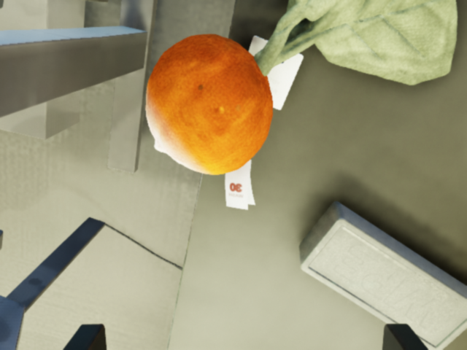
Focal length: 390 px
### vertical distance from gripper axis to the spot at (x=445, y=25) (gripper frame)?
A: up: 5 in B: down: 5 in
A

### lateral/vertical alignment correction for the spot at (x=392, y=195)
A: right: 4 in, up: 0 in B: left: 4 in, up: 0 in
A

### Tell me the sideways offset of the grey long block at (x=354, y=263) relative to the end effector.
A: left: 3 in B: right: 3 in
B

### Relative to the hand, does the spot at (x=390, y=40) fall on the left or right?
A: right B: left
A

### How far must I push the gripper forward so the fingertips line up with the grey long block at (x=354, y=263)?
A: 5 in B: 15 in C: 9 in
A

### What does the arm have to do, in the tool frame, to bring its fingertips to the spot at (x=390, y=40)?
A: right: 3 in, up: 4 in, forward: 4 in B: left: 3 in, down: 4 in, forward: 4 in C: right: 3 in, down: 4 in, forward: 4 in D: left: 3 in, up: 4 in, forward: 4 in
A

